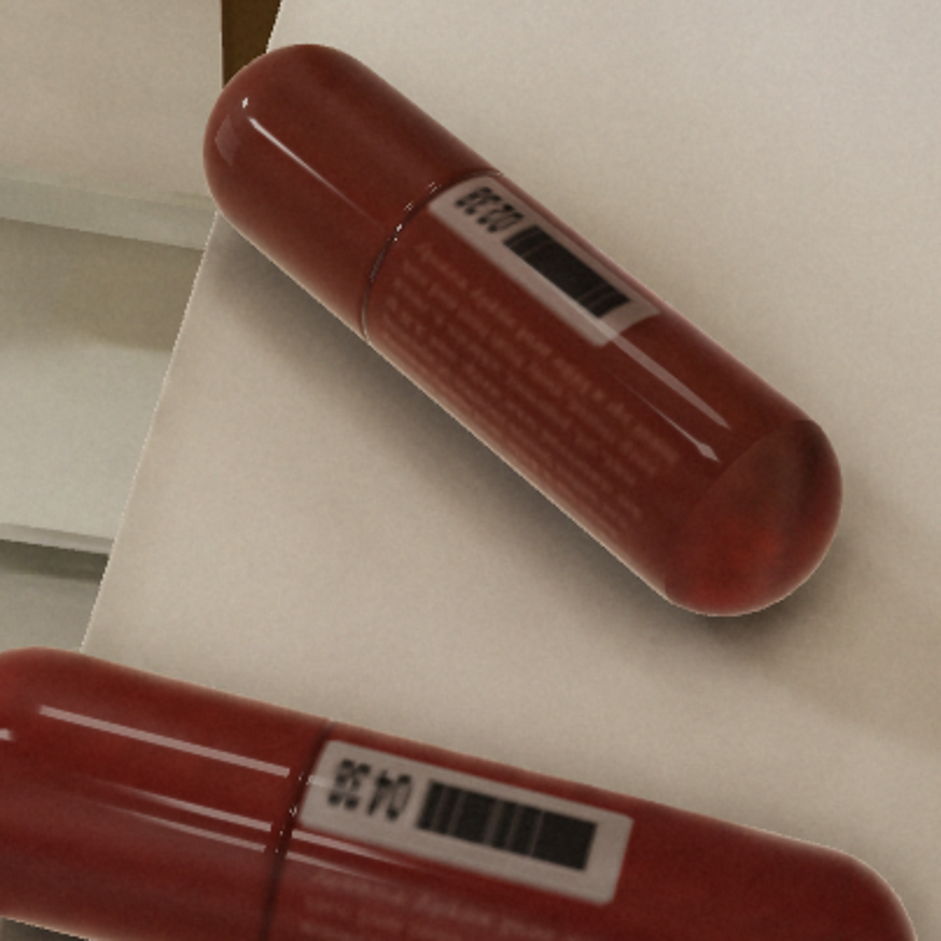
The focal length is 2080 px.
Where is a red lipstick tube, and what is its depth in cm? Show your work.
Pixel: (398, 244)
Opposite edges: (448, 411), (592, 243)
Span in pixels = √((592 - 448)² + (411 - 243)²) = 221 px
Actual span ≈ 2.1 cm
Depth = focal length × actual span / span in pixels = 2080 × 2.1 / 221 = 19.8 cm
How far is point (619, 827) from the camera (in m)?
0.158
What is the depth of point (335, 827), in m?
0.155
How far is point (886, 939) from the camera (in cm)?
15.7
